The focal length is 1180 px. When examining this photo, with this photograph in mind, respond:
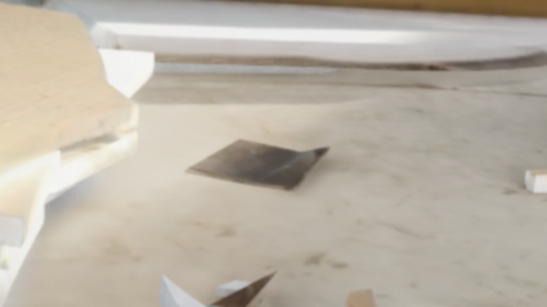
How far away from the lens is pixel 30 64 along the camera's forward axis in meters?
0.583

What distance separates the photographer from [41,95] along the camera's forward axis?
0.526 metres

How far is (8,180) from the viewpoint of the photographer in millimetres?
440

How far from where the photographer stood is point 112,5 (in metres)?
0.904

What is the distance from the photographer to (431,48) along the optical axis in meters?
0.839

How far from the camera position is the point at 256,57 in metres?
0.814

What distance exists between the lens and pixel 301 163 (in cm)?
64.4

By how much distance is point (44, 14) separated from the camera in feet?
2.349

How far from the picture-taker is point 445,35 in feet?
2.933
